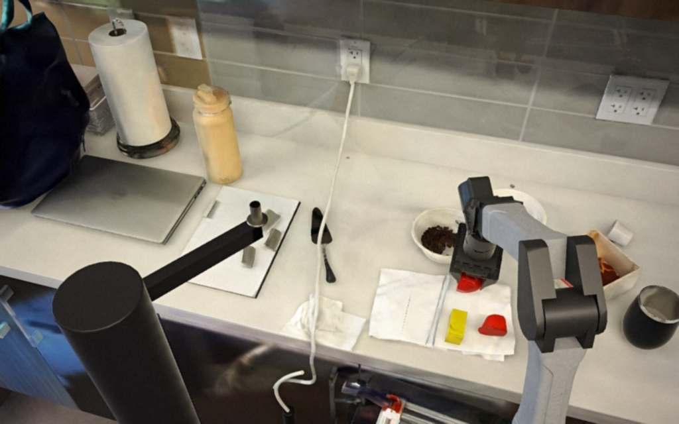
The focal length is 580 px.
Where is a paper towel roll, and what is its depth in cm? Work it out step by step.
Pixel: (114, 65)
Edge pixels: (104, 91), (158, 74)
Size in pixels = √((158 - 104)² + (91 - 74)²) = 57 px
True size ≈ 13.3 cm
Distance = focal length · true size / size in pixels = 580 · 13.3 / 57 = 135.3 cm
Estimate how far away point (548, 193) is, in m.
1.426
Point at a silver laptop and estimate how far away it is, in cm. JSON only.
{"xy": [167, 197], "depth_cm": 140.7}
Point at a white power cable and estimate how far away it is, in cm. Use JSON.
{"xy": [344, 132], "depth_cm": 137.8}
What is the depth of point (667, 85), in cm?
120.2
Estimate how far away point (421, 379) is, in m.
1.140
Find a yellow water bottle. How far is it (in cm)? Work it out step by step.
Pixel: (225, 166)
Edge pixels: (200, 148), (238, 141)
Size in pixels = √((238 - 200)² + (148 - 141)²) = 39 px
True size ≈ 9.1 cm
Distance = focal length · true size / size in pixels = 580 · 9.1 / 39 = 135.3 cm
